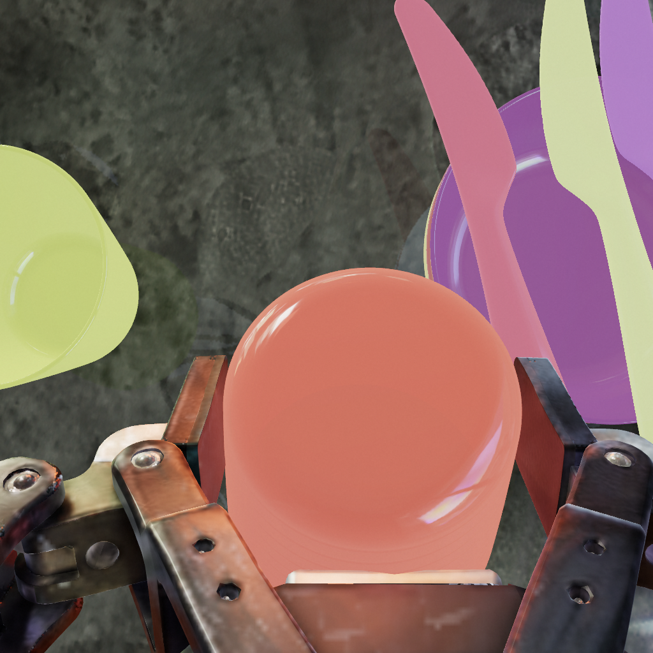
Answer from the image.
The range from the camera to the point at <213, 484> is 6 in.
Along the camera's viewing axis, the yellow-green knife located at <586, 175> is 10 in out.
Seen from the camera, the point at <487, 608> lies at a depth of 4 in.
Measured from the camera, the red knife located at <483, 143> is 10 in away.
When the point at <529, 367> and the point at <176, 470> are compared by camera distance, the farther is the point at <529, 367>.
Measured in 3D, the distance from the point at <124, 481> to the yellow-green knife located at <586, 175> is 8 in.
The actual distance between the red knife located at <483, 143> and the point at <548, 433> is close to 5 in.
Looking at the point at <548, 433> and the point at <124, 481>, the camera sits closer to the point at <124, 481>.
